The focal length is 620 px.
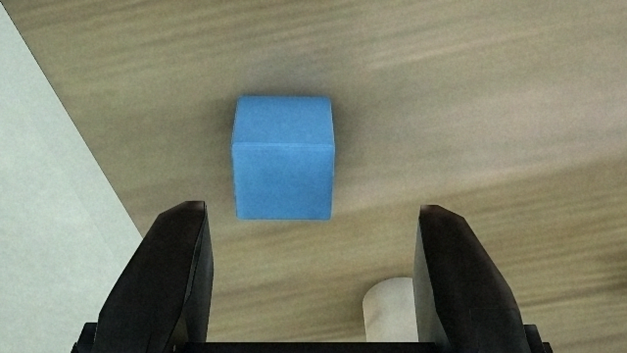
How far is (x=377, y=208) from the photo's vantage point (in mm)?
225

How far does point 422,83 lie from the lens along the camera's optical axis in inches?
7.64

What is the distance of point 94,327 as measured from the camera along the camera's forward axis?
0.419ft

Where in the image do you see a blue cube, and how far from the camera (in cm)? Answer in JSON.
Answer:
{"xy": [288, 164], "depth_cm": 17.8}

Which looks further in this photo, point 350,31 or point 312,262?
point 312,262

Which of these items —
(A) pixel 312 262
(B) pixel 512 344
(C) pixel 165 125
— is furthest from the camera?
(A) pixel 312 262

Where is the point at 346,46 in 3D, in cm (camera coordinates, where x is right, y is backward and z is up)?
(1.0, -18.6, 3.9)

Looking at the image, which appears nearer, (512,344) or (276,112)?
(512,344)

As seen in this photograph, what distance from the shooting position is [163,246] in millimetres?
141

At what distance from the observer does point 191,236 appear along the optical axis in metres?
0.14

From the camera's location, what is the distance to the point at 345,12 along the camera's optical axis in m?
0.18

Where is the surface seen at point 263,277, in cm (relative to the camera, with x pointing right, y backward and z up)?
(-2.0, -24.7, -4.0)

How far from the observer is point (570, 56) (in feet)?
0.62

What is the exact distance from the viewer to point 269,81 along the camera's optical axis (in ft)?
0.63

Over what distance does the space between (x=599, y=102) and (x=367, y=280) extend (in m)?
0.11

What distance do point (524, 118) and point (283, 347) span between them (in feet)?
0.39

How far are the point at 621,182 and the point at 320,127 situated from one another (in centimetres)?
11.5

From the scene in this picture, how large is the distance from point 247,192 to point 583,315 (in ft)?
0.54
